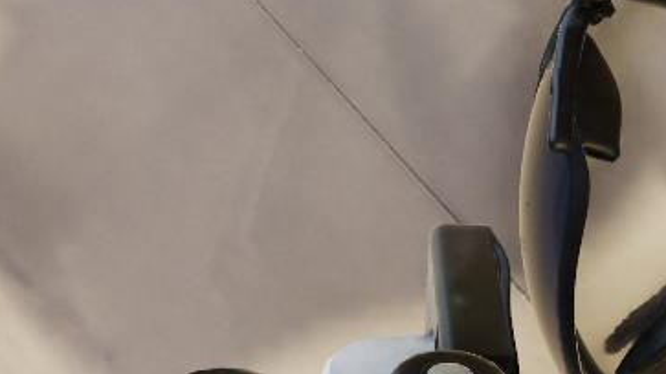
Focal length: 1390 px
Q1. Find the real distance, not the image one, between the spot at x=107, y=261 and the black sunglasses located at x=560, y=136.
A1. 122 mm

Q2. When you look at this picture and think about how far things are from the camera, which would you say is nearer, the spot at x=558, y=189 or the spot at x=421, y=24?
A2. The spot at x=558, y=189

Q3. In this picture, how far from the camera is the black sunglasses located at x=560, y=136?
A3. 212 mm

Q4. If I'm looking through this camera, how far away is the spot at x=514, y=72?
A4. 249 mm

